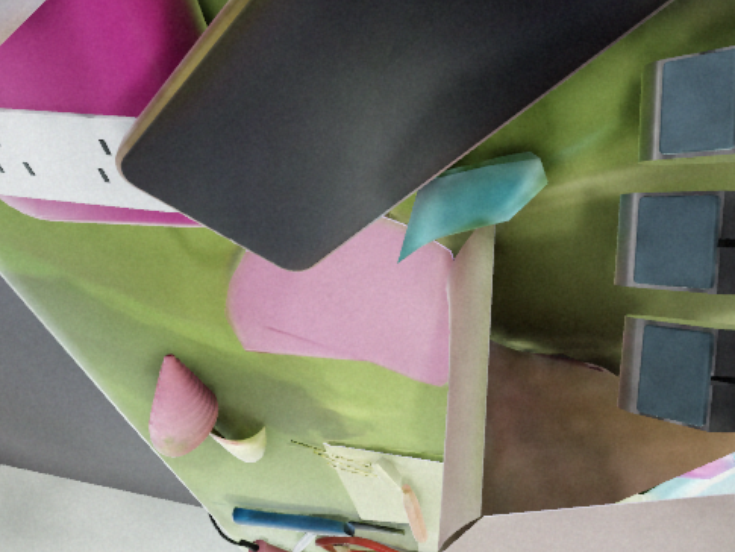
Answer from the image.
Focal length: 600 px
Which one is more in the foreground, the beige curved paper at x=499, y=492 or the utility knife at x=276, y=520?
The beige curved paper
For this image, is the pink ridged cone at x=170, y=429 less than 20 cm away from the camera? True or false?
False
I need to know: is point x=308, y=463 nearer the camera than point x=497, y=376 is? True or false?
False
Which is at less depth: point x=549, y=258 or point x=666, y=108?
Point x=666, y=108
Need to know the nearer one: point x=250, y=511 or point x=205, y=332.
Point x=205, y=332
How far is point x=322, y=357 from me, looking through this camera? Use centimeters.
~32.1 cm
